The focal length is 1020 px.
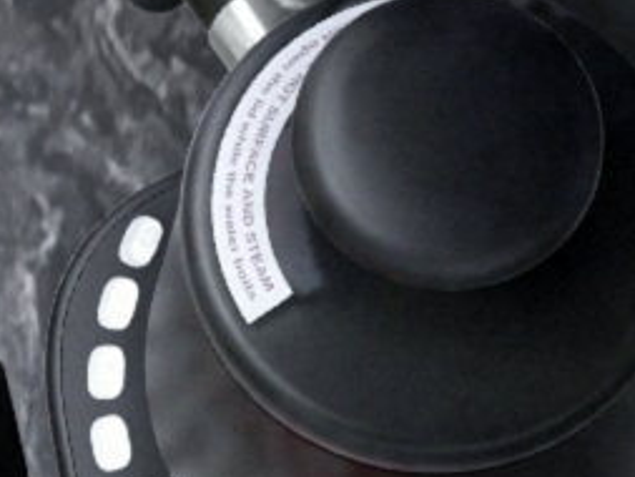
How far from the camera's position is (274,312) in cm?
14.0

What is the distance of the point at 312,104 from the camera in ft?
0.39

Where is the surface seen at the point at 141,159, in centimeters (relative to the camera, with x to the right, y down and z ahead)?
(-6.1, -2.7, 35.9)

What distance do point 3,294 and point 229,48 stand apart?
8.03 inches

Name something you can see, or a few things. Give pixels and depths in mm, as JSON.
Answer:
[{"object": "kettle lid", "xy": [515, 269], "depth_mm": 114}]

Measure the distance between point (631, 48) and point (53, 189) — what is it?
0.20 metres

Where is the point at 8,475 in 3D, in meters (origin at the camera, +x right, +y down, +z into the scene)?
(-0.037, 0.029, 0.125)

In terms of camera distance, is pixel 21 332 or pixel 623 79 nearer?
pixel 623 79

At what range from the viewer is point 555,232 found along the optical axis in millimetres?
113

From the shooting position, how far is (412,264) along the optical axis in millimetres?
113

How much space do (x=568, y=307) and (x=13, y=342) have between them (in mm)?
249

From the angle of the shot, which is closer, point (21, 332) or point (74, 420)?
point (74, 420)

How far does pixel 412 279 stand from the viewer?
114mm

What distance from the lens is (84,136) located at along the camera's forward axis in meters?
0.36

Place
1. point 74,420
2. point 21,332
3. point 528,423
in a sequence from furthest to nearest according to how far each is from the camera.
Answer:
point 21,332, point 74,420, point 528,423

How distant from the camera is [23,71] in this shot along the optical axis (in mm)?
370

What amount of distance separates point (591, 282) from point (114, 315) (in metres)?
0.20

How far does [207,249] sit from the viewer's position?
14.4 centimetres
